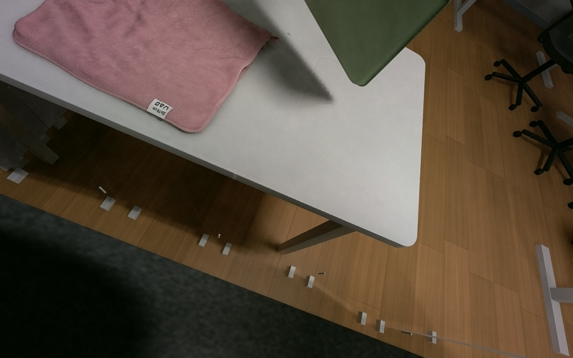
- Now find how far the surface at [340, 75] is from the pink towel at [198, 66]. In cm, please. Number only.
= 33.1
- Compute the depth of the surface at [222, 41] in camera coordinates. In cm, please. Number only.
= 50.8
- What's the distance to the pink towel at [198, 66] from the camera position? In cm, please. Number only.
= 46.7
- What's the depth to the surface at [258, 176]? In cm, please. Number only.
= 43.1
